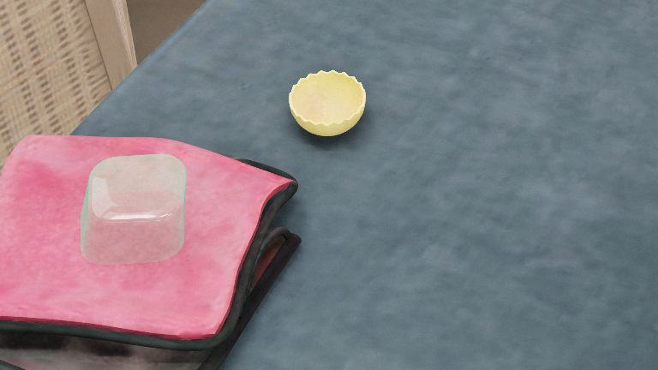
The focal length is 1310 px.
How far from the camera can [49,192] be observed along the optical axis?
2.438ft

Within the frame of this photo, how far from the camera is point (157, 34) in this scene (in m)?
2.003

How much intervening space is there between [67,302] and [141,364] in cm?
5.2

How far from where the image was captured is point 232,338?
69.2 cm

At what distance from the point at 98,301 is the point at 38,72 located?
39.19 inches

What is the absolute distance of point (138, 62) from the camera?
6.440ft

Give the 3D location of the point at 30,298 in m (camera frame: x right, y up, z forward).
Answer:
(-0.158, -0.060, 0.693)

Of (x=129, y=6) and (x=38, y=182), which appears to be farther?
(x=129, y=6)

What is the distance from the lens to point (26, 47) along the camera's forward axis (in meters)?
1.599

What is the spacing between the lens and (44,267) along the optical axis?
0.707 m

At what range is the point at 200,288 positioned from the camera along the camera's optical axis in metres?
0.696

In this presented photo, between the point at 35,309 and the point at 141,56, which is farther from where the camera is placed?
the point at 141,56

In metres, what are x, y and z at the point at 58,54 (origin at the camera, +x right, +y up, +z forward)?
(-0.339, 0.164, 1.645)

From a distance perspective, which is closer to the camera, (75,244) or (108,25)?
(75,244)

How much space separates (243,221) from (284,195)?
1.15 inches

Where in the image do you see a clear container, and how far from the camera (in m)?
[128,189], 0.699 m

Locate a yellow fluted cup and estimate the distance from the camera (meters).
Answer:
(331, 98), 0.813 meters

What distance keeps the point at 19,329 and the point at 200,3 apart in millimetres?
1410

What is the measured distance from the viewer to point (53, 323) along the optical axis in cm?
68.9
